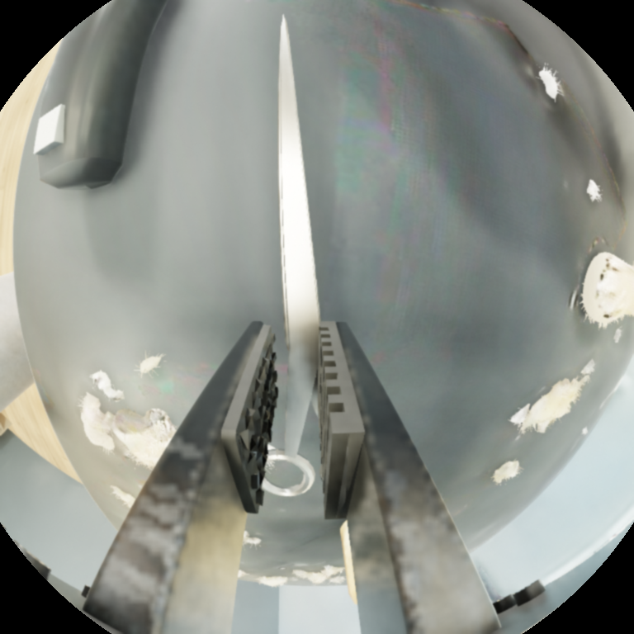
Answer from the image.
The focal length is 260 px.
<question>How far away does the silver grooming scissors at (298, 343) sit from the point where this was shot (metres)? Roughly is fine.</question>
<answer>0.07 metres</answer>
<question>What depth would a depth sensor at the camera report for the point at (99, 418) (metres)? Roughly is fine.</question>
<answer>0.11 metres</answer>
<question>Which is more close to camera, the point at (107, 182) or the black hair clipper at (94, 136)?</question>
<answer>The black hair clipper at (94, 136)</answer>
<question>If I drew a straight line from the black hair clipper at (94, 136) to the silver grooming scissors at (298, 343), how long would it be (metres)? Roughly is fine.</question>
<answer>0.10 metres</answer>
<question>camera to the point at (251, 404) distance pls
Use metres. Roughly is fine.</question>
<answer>0.04 metres</answer>
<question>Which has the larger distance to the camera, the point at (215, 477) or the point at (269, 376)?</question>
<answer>The point at (269, 376)</answer>
